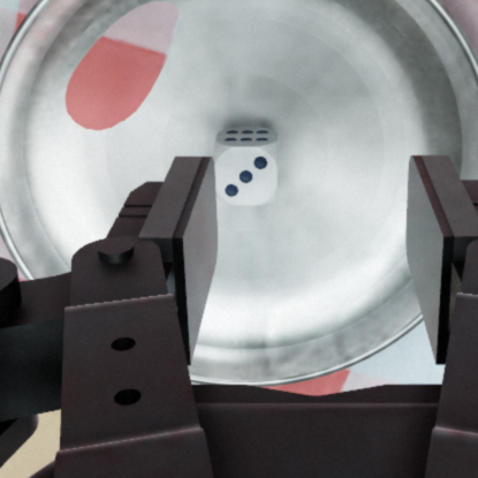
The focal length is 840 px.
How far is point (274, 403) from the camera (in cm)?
8.7
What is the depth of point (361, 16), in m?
0.23
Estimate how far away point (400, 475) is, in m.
0.08
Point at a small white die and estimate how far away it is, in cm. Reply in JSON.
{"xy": [255, 173], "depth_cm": 22.2}
